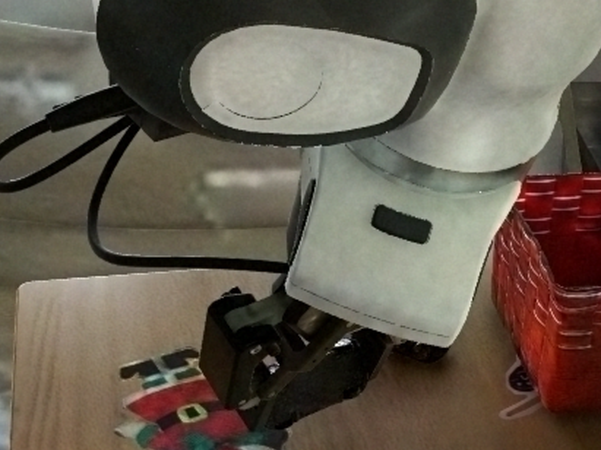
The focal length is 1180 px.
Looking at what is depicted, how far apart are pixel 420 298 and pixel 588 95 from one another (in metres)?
1.836

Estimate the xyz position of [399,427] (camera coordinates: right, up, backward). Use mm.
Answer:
(53, -108, -628)

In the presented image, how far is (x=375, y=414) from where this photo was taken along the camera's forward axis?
63.8cm

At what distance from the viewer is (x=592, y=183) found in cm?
70.8

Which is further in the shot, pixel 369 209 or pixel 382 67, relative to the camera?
pixel 369 209

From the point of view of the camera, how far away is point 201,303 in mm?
727

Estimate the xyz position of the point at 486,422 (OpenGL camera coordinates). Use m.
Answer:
(0.100, -0.107, -0.633)

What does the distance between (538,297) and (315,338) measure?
0.532 feet

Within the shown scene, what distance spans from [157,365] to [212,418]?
58mm

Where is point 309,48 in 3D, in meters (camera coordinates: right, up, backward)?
(0.003, 0.050, -0.337)

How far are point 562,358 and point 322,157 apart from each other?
25.3 centimetres

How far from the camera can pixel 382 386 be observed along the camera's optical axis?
0.659 m

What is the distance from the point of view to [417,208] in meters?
0.419

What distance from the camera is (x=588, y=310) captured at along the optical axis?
60.2 cm

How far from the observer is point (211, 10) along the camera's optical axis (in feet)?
1.067

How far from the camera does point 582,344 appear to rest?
61.4 cm

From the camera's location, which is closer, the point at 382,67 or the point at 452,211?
the point at 382,67

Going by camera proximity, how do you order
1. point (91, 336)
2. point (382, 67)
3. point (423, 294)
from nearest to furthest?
point (382, 67) < point (423, 294) < point (91, 336)

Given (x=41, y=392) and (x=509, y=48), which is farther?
(x=41, y=392)

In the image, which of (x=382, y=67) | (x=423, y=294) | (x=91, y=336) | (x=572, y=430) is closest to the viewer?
(x=382, y=67)

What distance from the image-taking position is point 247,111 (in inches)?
14.00

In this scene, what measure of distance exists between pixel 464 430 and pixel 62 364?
9.02 inches

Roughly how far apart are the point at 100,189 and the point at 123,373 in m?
0.176
